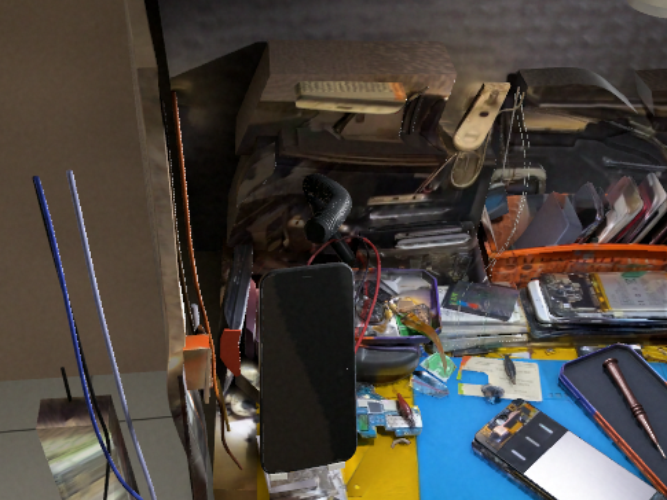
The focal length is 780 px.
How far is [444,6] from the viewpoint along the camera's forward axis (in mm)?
837

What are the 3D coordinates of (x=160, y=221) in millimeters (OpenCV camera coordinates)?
(-113, -18, 511)

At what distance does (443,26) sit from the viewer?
0.852m

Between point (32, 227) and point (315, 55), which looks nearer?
point (315, 55)

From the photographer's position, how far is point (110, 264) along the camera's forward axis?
1.528 m

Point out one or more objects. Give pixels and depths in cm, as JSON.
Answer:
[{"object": "stacked phone", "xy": [538, 300], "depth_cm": 85.8}, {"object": "blue circuit board", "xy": [366, 423], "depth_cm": 76.2}, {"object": "black phone", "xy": [303, 411], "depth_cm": 65.9}, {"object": "flat rectangular block", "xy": [450, 320], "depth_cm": 83.5}, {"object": "phone screen", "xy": [517, 437], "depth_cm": 74.6}]

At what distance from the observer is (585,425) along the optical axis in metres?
0.773

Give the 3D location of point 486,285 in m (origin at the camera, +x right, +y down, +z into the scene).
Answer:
(0.171, 0.039, 0.874)

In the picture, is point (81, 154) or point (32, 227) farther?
point (32, 227)

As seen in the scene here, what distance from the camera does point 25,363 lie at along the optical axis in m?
1.681

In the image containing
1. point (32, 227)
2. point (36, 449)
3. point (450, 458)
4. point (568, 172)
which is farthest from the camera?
point (36, 449)

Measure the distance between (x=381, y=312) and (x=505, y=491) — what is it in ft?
0.707

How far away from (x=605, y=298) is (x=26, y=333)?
1222 millimetres

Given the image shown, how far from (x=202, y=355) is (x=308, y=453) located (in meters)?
0.143

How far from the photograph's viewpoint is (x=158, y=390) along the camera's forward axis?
1687mm

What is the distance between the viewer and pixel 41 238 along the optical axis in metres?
1.474

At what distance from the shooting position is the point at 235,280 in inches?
31.22

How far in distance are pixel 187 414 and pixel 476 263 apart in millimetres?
388
